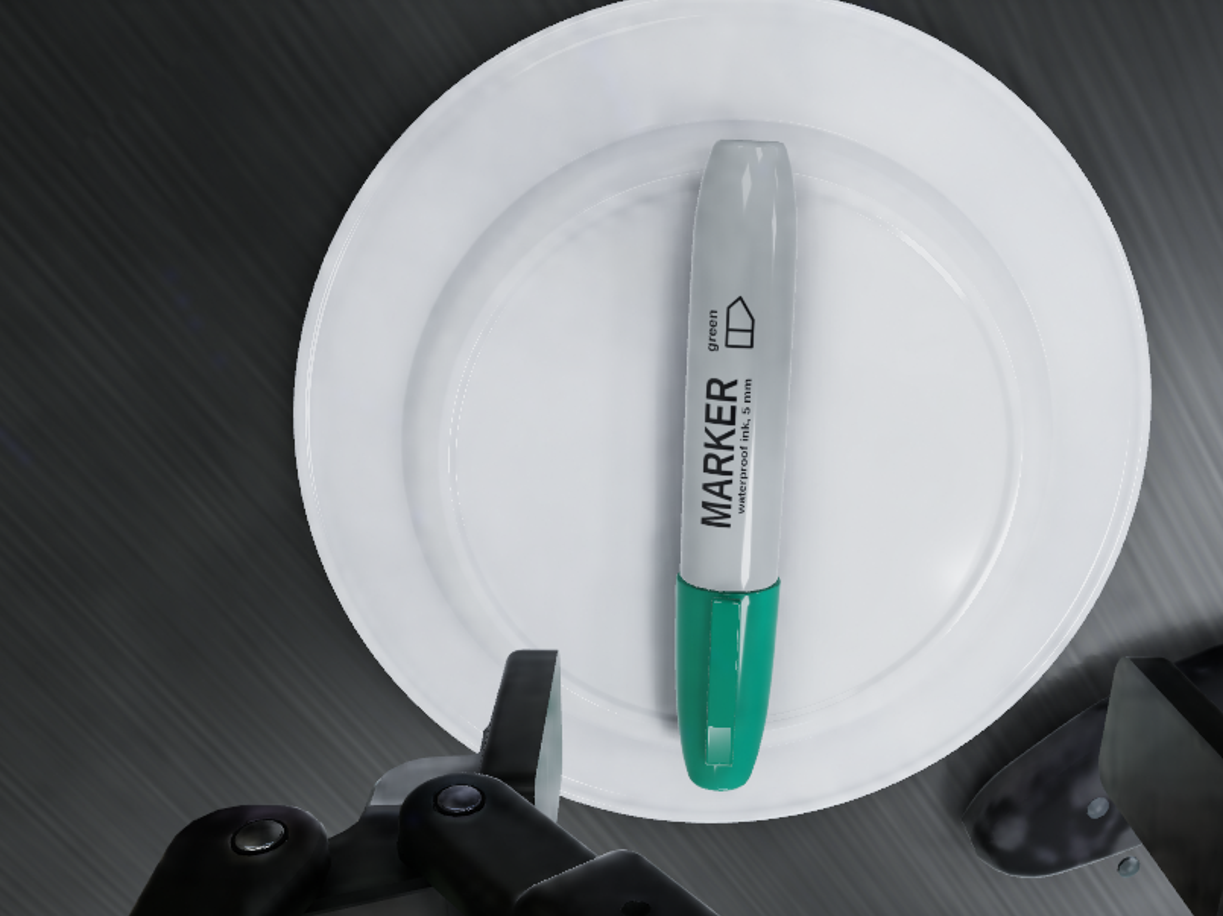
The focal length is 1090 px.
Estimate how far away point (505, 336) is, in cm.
21.9
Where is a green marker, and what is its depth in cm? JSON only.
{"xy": [728, 221], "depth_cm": 19.8}
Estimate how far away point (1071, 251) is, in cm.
23.0
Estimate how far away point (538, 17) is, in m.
0.209
